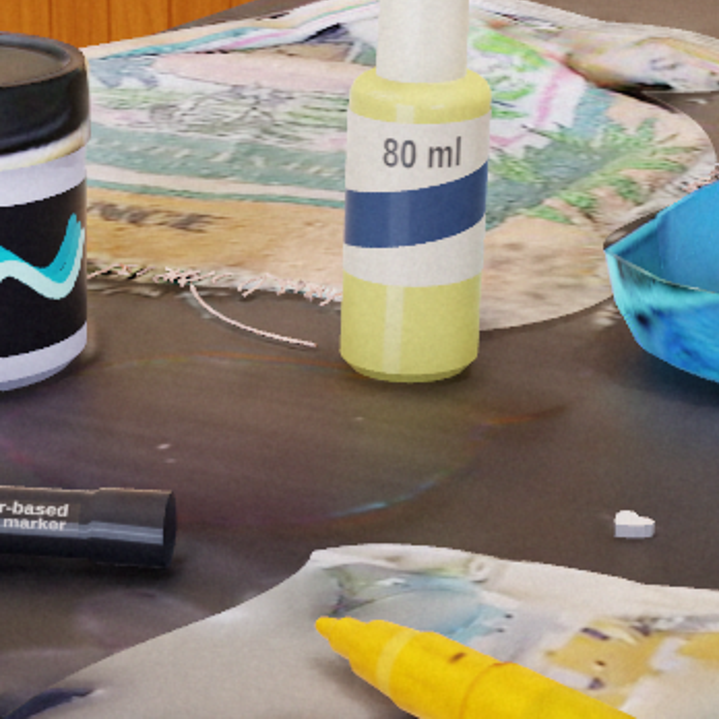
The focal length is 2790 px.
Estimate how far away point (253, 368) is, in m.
0.686
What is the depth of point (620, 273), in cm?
69.1
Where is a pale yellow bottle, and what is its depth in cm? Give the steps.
Pixel: (391, 288)
Edges: (409, 381), (420, 83)
Apparent span = sqrt((420 - 409)^2 + (381 - 83)^2) = 298 px
Physical span: about 7.3 cm
Distance from the camera = focal length * physical span / apparent span = 2790 * 7.3 / 298 = 68.3 cm
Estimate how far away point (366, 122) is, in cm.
66.0
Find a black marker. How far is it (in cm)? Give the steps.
Pixel: (73, 532)
Edges: (85, 559), (89, 492)
Apparent span = sqrt((89 - 85)^2 + (559 - 492)^2) = 67 px
Physical span: about 1.4 cm
Distance from the camera = focal length * physical span / apparent span = 2790 * 1.4 / 67 = 58.3 cm
